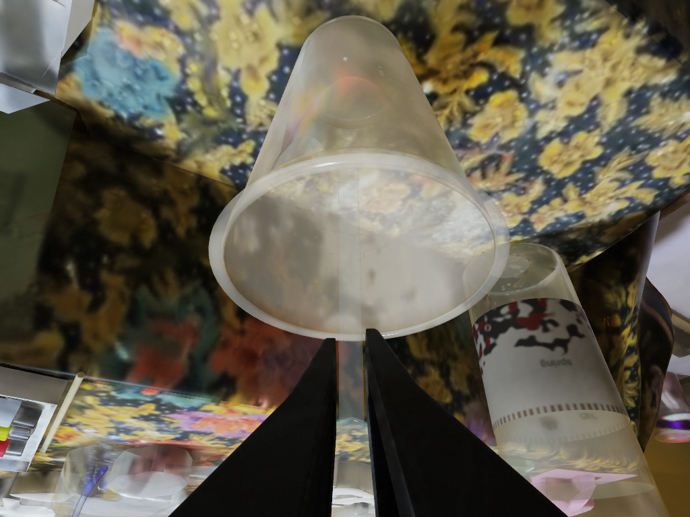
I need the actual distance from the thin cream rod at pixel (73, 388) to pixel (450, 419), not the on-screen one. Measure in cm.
~17.6 cm
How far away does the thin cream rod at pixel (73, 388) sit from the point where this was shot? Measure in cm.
~17.4 cm
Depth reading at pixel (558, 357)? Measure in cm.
~22.5 cm
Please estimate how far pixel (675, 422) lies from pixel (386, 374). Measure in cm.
~109.9 cm
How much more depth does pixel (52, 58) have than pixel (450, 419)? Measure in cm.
~9.0 cm
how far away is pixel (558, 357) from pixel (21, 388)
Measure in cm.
~25.6 cm
